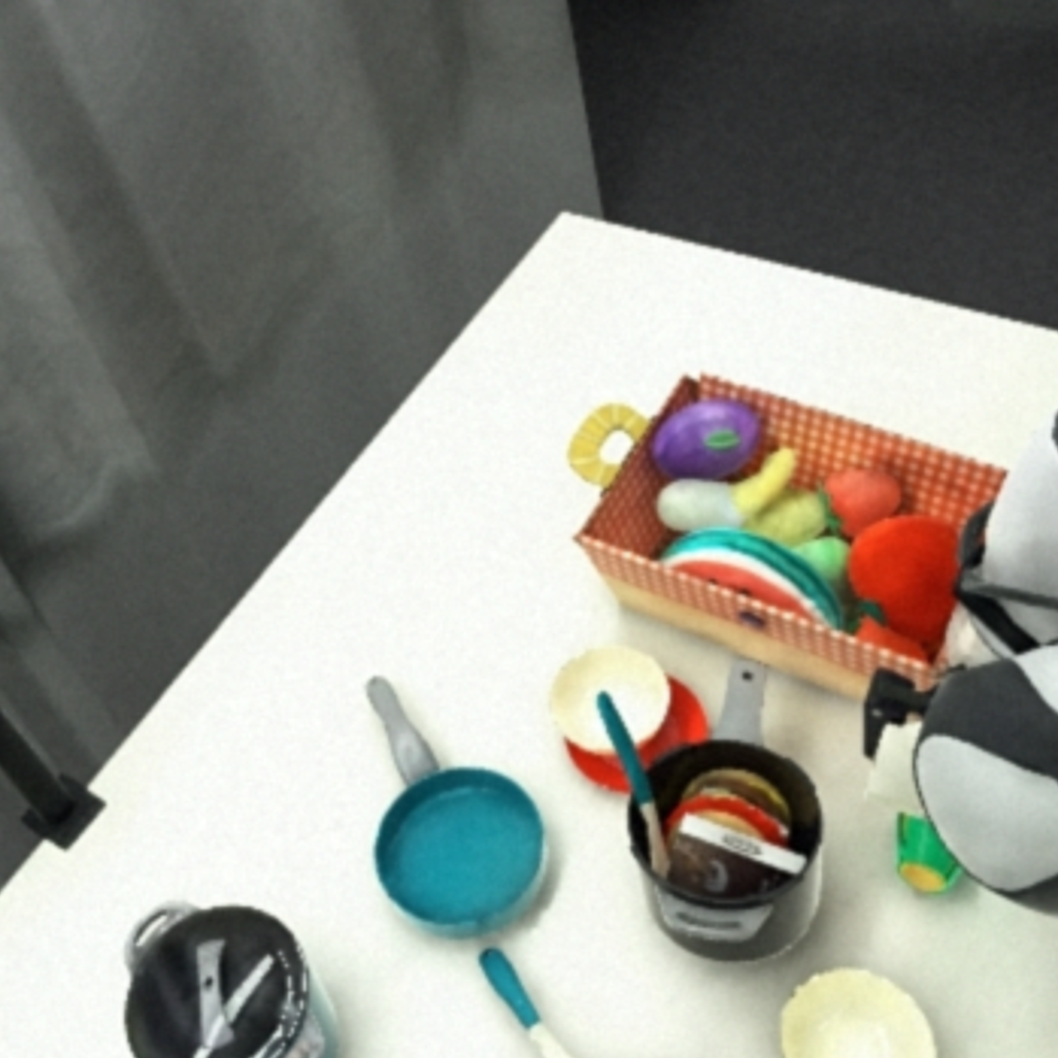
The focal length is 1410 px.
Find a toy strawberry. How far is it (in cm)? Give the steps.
Pixel: (853, 498)
Opposite edges: (822, 503), (896, 503)
Span in the image = 896 - 822 = 74 px
Real span ≈ 5.1 cm
Depth = focal length × real span / span in the image = 1410 × 5.1 / 74 = 97.2 cm
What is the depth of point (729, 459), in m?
1.018
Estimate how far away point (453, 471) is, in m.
1.188
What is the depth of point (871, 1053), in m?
0.806
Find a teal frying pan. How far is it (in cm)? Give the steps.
Pixel: (468, 850)
Opposite edges: (385, 809), (532, 802)
Span in the image = √((532 - 385)² + (809 - 802)²) = 147 px
Real span ≈ 10.0 cm
Depth = focal length × real span / span in the image = 1410 × 10.0 / 147 = 95.9 cm
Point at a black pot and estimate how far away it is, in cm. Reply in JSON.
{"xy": [744, 932], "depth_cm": 78.3}
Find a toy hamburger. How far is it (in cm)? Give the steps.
Pixel: (756, 816)
Opposite edges: (673, 814), (787, 808)
Span in the image = √((787 - 673)² + (814 - 808)²) = 114 px
Real span ≈ 7.0 cm
Depth = focal length × real span / span in the image = 1410 × 7.0 / 114 = 86.6 cm
